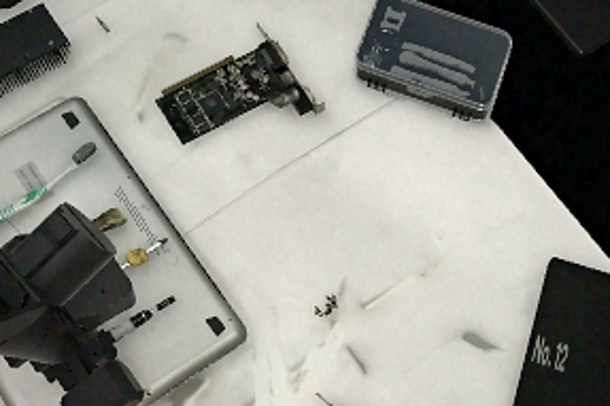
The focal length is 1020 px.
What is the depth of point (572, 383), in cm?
102.8
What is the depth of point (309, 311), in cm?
104.8
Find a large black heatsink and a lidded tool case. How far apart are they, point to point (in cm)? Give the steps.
Large black heatsink: pixel (1, 49), depth ~ 108.2 cm
Lidded tool case: pixel (458, 54), depth ~ 110.6 cm
Difference across the image ~ 48.4 cm
Depth difference = 110.6 - 108.2 = 2.4 cm
Distance = sqrt(difference across the image**2 + depth difference**2) = sqrt(48.4**2 + 2.4**2) = 48.5 cm
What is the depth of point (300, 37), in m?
1.149
